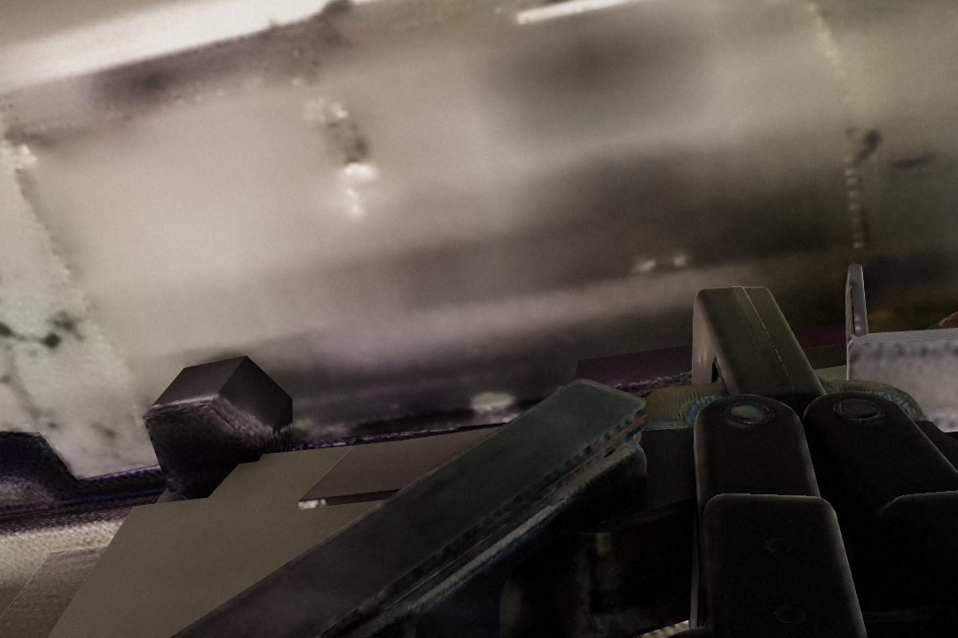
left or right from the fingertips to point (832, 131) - right
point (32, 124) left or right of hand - left
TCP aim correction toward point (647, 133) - 1 millimeter to the left, then 4 millimeters up
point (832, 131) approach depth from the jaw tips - 99 millimeters
